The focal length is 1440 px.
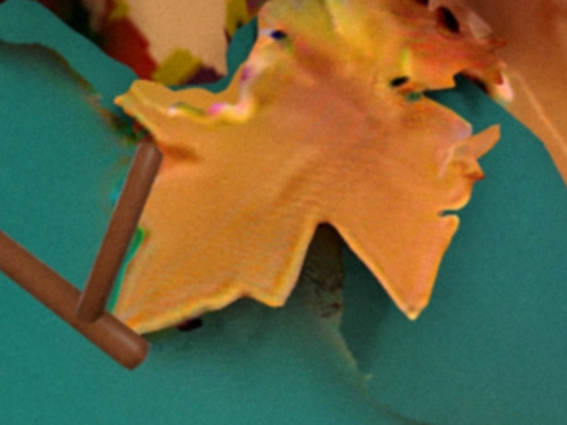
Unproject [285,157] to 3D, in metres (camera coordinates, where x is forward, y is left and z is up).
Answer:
(0.305, -0.001, 0.012)

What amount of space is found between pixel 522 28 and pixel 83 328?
0.733 ft

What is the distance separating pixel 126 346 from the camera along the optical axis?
135 millimetres

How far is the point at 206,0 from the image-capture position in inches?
12.65

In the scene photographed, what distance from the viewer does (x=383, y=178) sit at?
0.959 feet

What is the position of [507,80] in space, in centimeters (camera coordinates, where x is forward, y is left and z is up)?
(34.0, -5.3, 3.1)

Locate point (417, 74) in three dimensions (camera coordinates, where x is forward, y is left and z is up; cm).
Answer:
(32.9, -3.1, 3.2)

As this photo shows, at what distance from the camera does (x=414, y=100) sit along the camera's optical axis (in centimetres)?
32.0

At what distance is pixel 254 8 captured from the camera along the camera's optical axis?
33.4 cm

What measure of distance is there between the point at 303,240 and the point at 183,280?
0.03m

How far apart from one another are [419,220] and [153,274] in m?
0.05

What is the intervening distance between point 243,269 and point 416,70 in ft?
0.24

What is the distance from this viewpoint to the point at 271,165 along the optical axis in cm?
30.4

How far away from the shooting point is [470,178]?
0.29 meters

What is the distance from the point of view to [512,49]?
1.121 feet

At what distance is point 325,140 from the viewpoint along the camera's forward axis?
307 millimetres
